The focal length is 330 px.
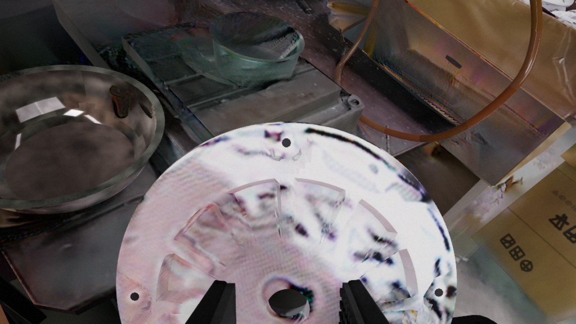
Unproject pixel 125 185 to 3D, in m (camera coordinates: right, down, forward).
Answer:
(-0.180, 0.026, 0.362)

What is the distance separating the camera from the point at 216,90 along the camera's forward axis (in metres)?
0.445

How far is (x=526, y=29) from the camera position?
0.504 m

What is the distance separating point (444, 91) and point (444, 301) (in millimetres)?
633

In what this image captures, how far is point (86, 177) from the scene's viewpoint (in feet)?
1.294

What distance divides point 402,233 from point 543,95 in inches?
20.10

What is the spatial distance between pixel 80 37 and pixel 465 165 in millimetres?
766

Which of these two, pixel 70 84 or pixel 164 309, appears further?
pixel 70 84

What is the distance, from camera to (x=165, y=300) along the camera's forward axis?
127 mm

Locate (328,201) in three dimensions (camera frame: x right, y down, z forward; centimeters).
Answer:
(1.6, 1.5, 12.6)

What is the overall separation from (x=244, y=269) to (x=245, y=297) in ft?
0.037

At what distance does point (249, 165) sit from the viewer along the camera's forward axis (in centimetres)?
12.1

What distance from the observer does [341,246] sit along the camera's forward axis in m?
0.123

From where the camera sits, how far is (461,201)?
82.3cm

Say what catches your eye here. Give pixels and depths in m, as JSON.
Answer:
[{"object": "metal bowl", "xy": [98, 157], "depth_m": 0.416}, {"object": "orange-brown hose", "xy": [473, 121], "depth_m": 0.406}]

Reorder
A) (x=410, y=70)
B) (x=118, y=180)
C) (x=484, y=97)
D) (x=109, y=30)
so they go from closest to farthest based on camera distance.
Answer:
(x=118, y=180)
(x=109, y=30)
(x=484, y=97)
(x=410, y=70)

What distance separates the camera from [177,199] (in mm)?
123

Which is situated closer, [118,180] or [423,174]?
[118,180]
